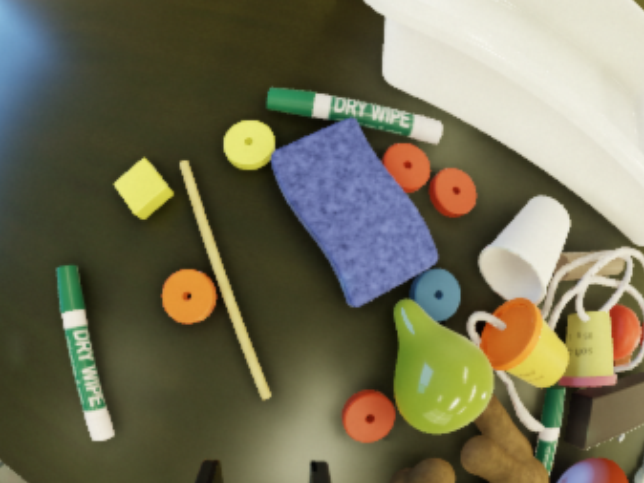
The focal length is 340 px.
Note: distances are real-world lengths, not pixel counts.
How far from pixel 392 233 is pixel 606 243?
9.10 inches

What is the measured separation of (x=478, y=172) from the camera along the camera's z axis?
0.243 metres

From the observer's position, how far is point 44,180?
0.688 feet

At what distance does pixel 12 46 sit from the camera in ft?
0.758

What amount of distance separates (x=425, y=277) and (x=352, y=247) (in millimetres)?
52

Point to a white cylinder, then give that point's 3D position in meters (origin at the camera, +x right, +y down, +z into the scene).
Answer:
(536,226), at (0.140, -0.013, 0.195)

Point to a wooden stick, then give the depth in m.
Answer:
[234,315], 0.201 m

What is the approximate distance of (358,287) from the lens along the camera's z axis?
200 millimetres

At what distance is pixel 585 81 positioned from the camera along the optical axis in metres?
0.280

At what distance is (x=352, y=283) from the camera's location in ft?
0.655

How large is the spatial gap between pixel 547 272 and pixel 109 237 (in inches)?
11.43

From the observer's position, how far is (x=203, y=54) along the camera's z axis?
0.240 meters

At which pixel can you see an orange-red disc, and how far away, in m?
(409,172), 0.224 m

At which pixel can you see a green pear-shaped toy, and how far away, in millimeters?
[432,356], 170 millimeters

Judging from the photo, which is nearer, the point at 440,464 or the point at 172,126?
the point at 440,464

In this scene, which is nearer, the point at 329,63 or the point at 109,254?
the point at 109,254

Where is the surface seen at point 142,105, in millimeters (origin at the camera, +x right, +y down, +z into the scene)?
(-135, -109, 228)

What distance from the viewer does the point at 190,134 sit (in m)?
0.226

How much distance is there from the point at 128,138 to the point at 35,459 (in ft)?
0.907

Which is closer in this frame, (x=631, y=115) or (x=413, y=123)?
(x=413, y=123)

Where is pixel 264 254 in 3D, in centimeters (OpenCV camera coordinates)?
(-3.6, 0.8, 21.6)
